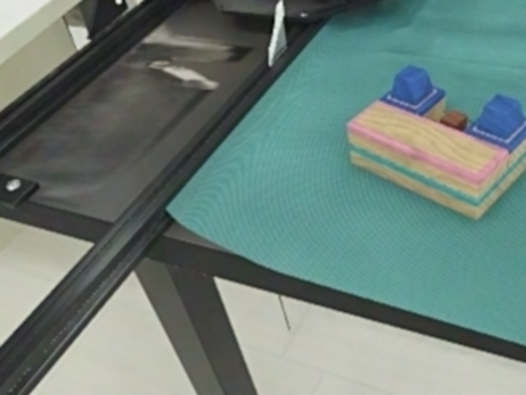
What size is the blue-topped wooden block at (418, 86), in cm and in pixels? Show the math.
Actual span ~ 2.8 cm
Edges: (408, 113), (425, 70)
Span in the image = sqrt((425 - 408)**2 + (113 - 70)**2) = 46 px
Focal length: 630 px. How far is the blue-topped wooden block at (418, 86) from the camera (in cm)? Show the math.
Depth = focal length * actual span / span in the image = 630 * 2.8 / 46 = 38.3 cm
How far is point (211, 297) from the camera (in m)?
0.646
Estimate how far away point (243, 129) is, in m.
0.440
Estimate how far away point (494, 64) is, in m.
0.476
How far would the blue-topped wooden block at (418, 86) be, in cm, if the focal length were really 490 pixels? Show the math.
Depth = focal length * actual span / span in the image = 490 * 2.8 / 46 = 29.8 cm
